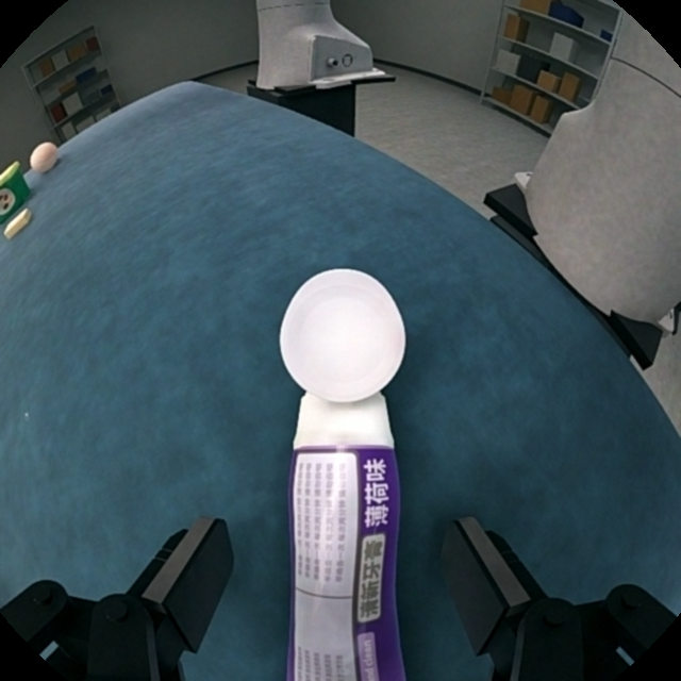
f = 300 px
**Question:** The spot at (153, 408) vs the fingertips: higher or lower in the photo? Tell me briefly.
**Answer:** In the photo, the spot at (153, 408) appears higher than the fingertips.

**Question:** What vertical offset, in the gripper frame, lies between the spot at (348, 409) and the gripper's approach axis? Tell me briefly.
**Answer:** 40 millimeters up in the tool frame.

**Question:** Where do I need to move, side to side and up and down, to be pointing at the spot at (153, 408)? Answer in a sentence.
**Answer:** The offset is 86 millimeters to the left and 26 millimeters up.

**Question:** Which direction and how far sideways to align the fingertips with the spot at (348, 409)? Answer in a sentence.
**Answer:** It's 3 millimeters to the right.

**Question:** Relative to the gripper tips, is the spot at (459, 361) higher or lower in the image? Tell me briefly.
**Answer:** In the image, the spot at (459, 361) appears higher than the gripper tips.

